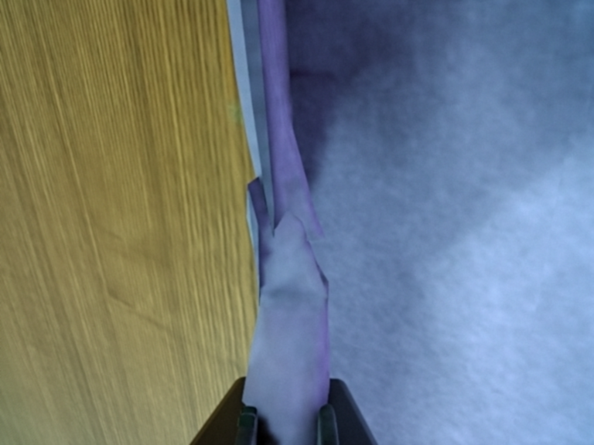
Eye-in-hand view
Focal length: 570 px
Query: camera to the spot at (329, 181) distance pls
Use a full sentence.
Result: The distance between the lens and the spot at (329, 181) is 0.151 meters.
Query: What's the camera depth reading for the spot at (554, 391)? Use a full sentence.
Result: The z-distance from the camera to the spot at (554, 391) is 0.136 meters.
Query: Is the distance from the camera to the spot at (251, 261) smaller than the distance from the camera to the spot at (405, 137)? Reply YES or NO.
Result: NO
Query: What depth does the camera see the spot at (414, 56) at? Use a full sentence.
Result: The camera is separated from the spot at (414, 56) by 0.125 meters.
